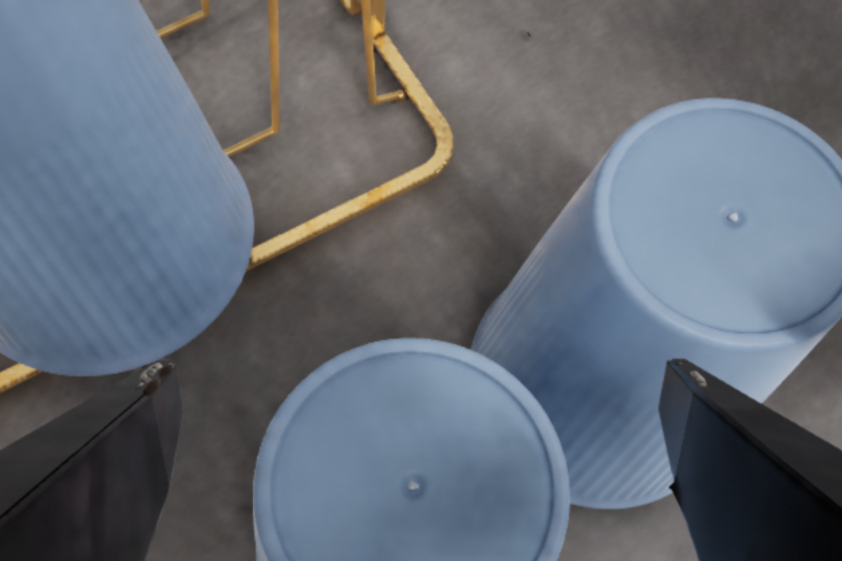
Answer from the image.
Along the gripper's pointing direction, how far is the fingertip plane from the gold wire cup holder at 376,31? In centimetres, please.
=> 20 centimetres.
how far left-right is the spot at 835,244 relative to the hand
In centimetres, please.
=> 8 centimetres right.
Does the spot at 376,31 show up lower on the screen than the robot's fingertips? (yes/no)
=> No.
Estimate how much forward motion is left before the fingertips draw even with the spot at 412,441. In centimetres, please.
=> 1 centimetre.
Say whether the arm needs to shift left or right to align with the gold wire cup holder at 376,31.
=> Left.
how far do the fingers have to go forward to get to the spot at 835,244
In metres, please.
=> 0.04 metres.
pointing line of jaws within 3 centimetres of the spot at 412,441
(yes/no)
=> Yes.
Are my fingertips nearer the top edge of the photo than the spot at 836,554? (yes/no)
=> Yes.
